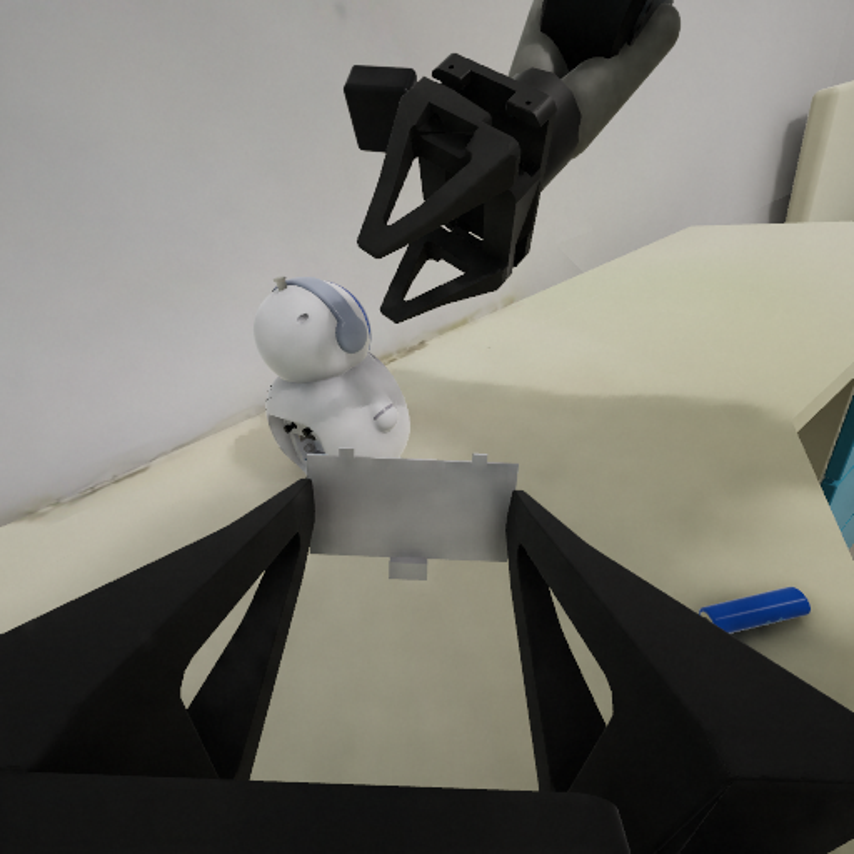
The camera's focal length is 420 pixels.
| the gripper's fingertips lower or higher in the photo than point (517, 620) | Higher. |
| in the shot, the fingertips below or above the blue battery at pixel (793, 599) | Above. |
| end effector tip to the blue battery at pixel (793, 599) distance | 0.223 m. |
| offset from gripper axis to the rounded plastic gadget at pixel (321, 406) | Left by 0.079 m / down by 0.075 m. |
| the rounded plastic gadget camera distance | 0.321 m. |
